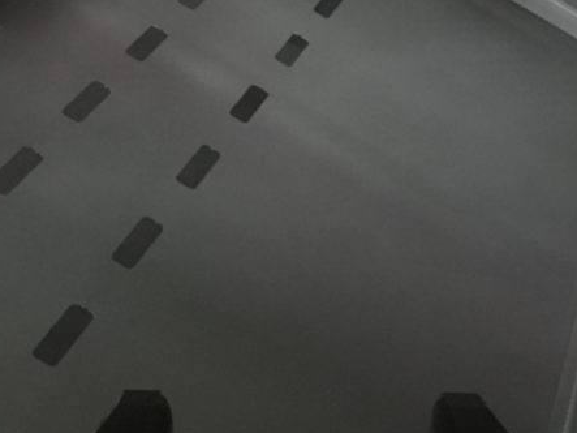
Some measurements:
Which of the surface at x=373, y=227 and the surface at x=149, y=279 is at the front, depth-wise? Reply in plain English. The surface at x=149, y=279 is the nearer one.
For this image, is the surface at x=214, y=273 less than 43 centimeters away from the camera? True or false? True.
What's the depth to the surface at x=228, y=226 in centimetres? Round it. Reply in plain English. It's 33 centimeters away.
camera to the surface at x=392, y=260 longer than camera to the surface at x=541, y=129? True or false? False.
